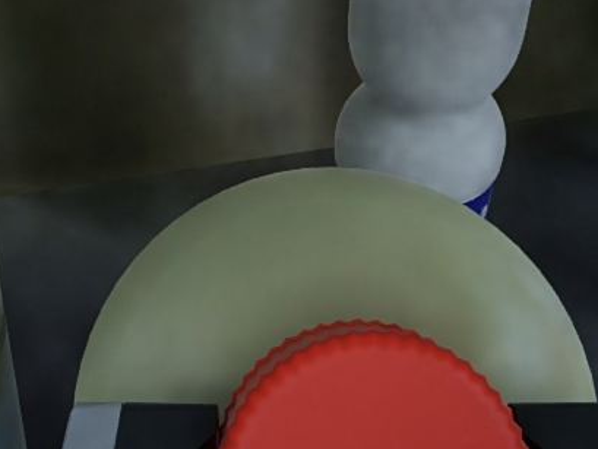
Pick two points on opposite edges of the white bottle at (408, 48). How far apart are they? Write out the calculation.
True size ≈ 6.0 cm
Edge pixels: (348, 38), (511, 67)
Apparent size = √((511 − 348)² + (67 − 38)²) = 166 px
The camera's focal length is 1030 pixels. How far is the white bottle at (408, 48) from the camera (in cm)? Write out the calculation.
Depth = focal length × true size ÷ apparent size = 1030 × 6.0 ÷ 166 = 37.2 cm
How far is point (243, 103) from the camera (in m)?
0.561
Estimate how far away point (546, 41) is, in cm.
59.4
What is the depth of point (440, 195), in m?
0.152
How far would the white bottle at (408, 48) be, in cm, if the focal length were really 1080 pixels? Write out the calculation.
Depth = focal length × true size ÷ apparent size = 1080 × 6.0 ÷ 166 = 39.0 cm
